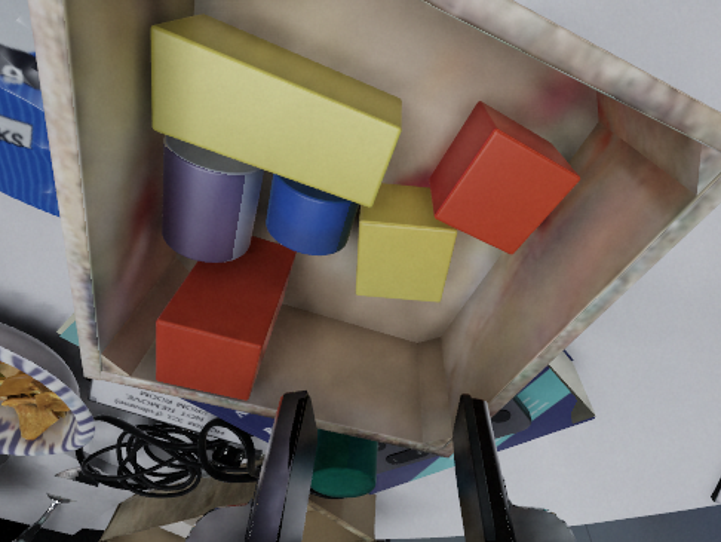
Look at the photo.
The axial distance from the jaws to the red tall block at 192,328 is 1.6 centimetres.
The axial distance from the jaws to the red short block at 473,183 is 3.9 centimetres.
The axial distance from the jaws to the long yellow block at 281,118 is 3.9 centimetres.
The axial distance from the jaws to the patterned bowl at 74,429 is 9.3 centimetres.
